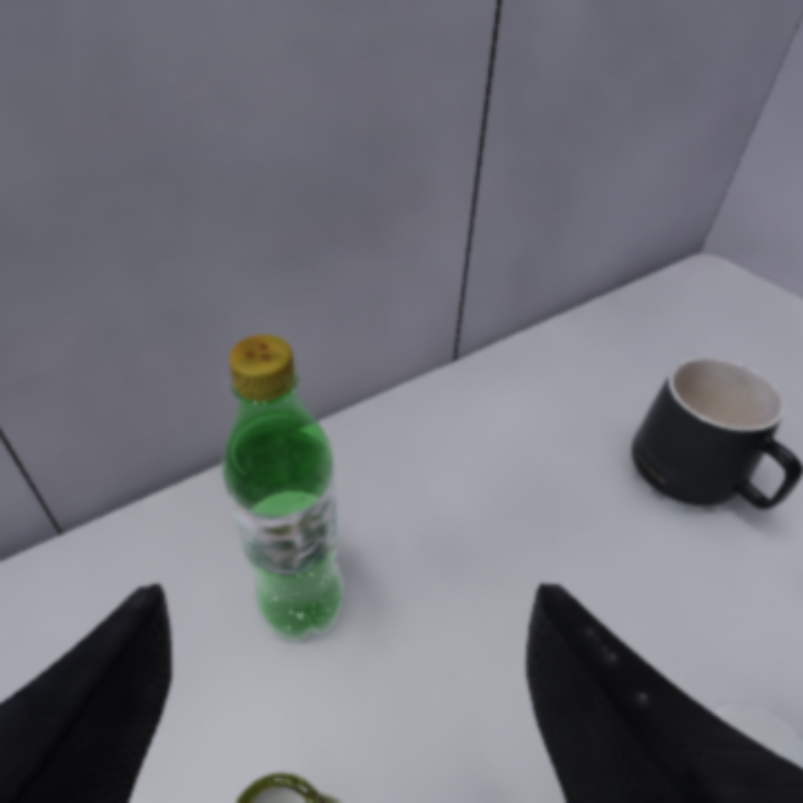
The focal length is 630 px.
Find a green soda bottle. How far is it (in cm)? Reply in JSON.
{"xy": [295, 598], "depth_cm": 40.3}
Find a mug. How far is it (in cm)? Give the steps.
Location: (703, 467)
Endpoints: (692, 506), (759, 372)
Size in pixels = √((759 − 692)² + (506 − 372)²) = 150 px
True size ≈ 11.8 cm
Depth = focal length × true size / size in pixels = 630 × 11.8 / 150 = 49.6 cm
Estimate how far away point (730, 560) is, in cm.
48.6
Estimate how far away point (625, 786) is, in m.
0.087
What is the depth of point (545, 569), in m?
0.484
